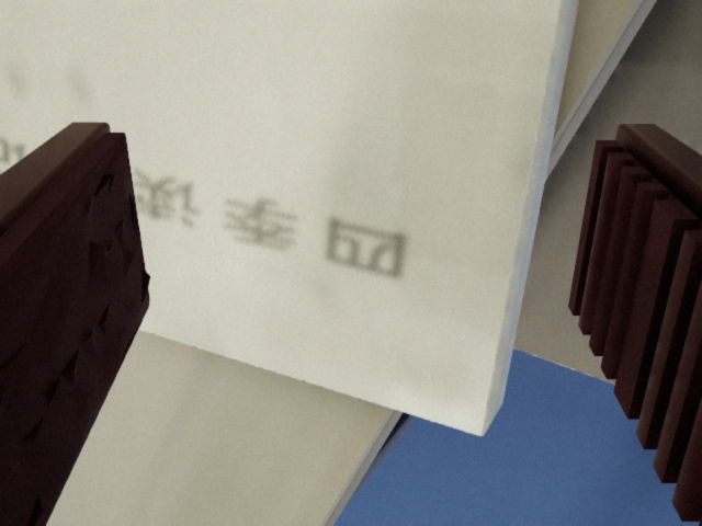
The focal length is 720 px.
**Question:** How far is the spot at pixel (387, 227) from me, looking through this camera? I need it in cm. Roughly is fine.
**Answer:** 15 cm

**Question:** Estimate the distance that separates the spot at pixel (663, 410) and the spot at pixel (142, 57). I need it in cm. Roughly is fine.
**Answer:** 14 cm

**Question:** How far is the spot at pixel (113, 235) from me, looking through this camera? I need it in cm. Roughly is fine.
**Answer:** 7 cm

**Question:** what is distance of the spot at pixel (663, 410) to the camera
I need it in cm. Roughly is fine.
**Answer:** 6 cm

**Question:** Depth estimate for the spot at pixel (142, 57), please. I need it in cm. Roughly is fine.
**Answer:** 17 cm

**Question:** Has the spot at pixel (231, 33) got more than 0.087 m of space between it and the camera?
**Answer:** yes

